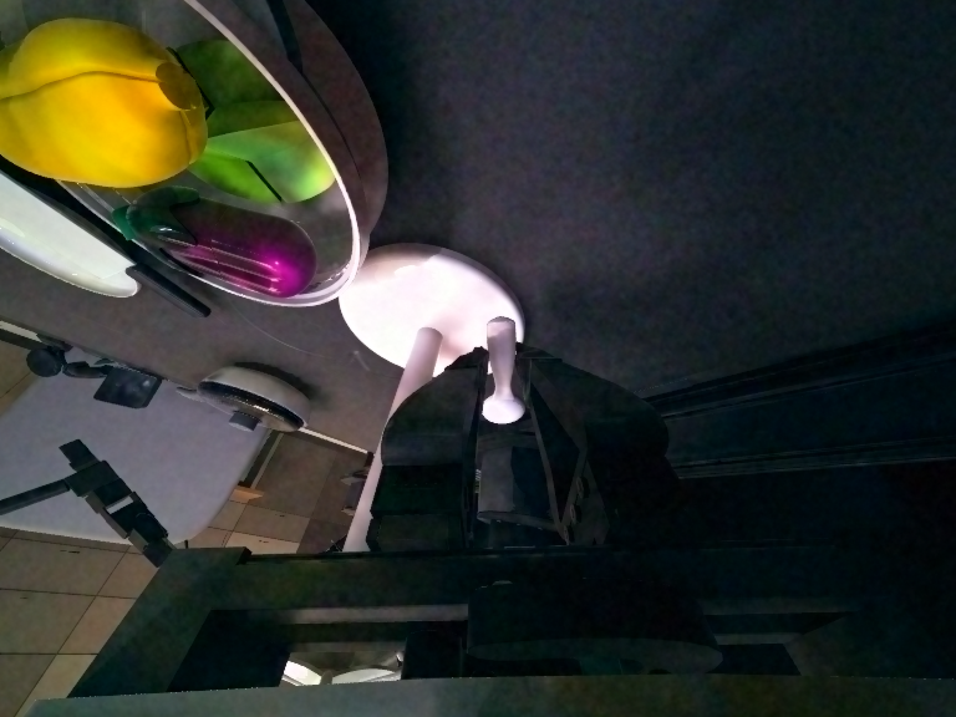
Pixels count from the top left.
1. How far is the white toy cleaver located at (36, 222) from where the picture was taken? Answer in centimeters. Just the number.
19.3
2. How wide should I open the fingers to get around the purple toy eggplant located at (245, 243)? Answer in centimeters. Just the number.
3.5
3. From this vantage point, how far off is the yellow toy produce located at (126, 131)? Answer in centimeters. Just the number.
7.6
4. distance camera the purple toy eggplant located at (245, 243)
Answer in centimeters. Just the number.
12.3
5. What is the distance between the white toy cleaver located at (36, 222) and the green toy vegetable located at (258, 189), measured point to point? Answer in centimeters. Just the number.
19.3
